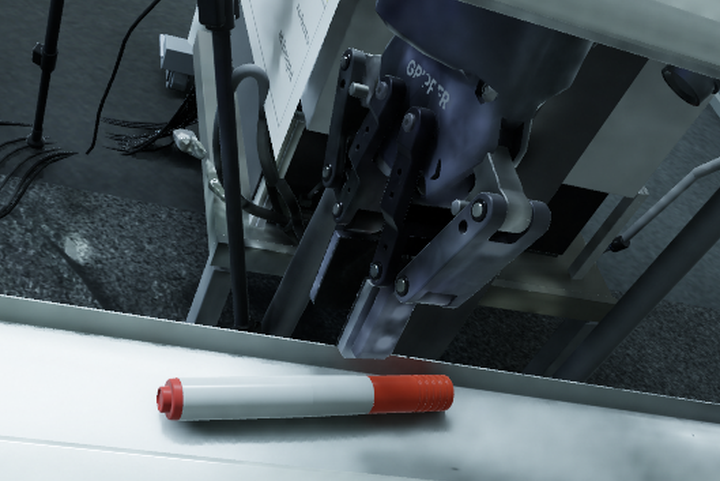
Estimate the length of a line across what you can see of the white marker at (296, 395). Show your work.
Actual span ≈ 9.5 cm
Edge pixels: (156, 399), (374, 393)
Apparent span = √((374 - 156)² + (399 - 393)²) = 218 px
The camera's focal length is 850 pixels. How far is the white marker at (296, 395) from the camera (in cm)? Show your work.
Depth = focal length · actual span / apparent span = 850 · 9.5 / 218 = 37.0 cm
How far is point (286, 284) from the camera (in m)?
0.94
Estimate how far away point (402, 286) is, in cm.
30.6
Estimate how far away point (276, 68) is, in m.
0.81
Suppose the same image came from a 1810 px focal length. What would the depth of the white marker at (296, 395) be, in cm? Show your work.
Depth = focal length · actual span / apparent span = 1810 · 9.5 / 218 = 78.9 cm
